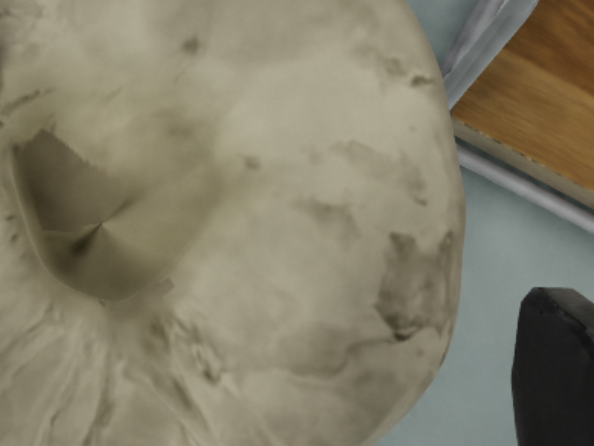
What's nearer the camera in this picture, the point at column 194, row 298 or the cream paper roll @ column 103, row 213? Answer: the point at column 194, row 298
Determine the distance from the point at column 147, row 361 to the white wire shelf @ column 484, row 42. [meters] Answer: approximately 0.107 m
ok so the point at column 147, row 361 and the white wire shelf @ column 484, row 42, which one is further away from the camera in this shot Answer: the white wire shelf @ column 484, row 42
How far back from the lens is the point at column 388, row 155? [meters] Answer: approximately 0.218 m
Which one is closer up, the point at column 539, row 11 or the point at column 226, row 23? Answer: the point at column 226, row 23
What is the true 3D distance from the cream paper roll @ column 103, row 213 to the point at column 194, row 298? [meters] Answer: approximately 0.038 m
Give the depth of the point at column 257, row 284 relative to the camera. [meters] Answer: approximately 0.203 m
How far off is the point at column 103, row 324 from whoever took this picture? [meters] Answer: approximately 0.209 m
